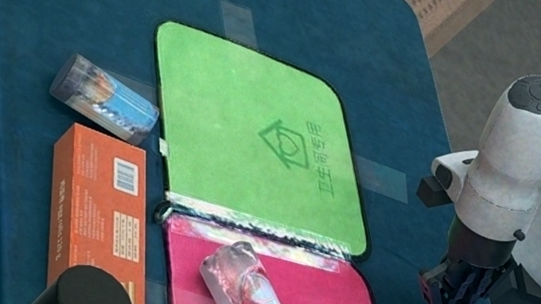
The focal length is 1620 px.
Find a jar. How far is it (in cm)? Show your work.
Position in the image: (102, 104)
Edges: (80, 84), (150, 131)
Apparent span = sqrt((150 - 80)^2 + (131 - 84)^2) = 84 px
Physical span: about 9.3 cm
Depth = focal length * physical span / apparent span = 1620 * 9.3 / 84 = 179.4 cm
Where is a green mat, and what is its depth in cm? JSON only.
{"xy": [291, 158], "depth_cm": 200.1}
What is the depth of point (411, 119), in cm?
223.1
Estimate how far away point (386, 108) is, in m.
2.206
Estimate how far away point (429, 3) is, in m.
2.910
